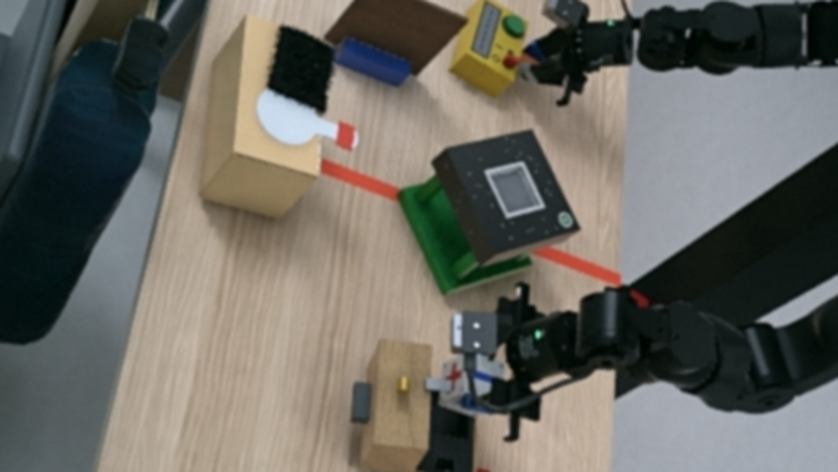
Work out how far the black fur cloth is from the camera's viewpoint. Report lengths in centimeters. 136
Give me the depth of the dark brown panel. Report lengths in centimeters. 153
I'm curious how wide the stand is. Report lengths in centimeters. 17
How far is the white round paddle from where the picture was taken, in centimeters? 134
